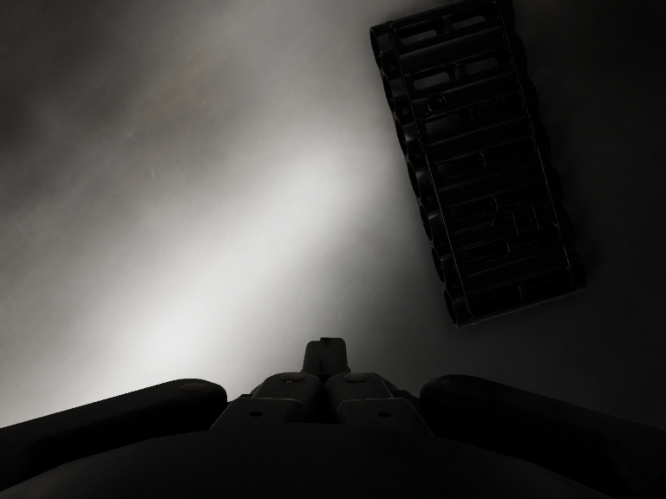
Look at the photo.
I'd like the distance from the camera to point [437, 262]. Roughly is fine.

approx. 0.31 m

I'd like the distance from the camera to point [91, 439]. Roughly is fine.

approx. 0.10 m

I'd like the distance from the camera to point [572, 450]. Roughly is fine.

approx. 0.09 m

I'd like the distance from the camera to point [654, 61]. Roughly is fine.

approx. 0.30 m

